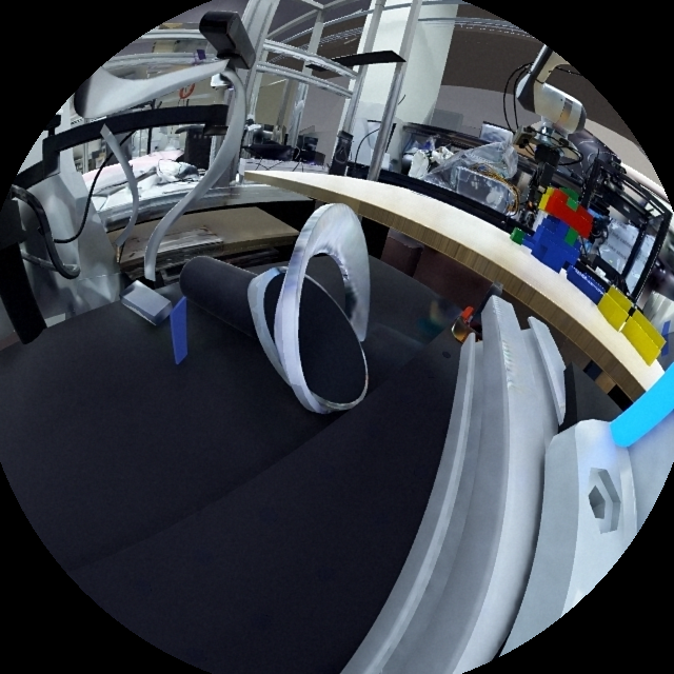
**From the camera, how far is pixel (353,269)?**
Maybe 5.6 inches.

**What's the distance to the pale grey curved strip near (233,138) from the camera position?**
I'd estimate 4.4 inches.

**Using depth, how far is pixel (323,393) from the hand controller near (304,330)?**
It comes to 1.0 inches.

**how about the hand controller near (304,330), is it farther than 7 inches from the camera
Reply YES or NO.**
NO

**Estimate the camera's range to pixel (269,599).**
Roughly 1.5 inches from the viewpoint.

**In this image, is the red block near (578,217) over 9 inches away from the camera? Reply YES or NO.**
YES

